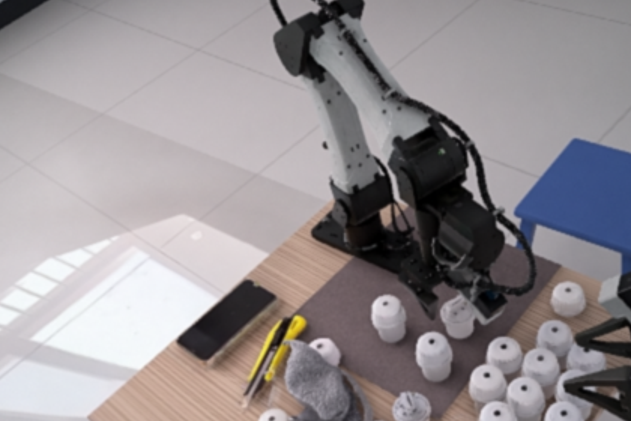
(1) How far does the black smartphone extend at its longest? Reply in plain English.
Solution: Around 0.16 m long.
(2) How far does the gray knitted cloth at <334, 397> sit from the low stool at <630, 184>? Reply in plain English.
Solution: About 0.93 m, straight-line.
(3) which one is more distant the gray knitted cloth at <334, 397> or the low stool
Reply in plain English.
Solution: Farther: the low stool
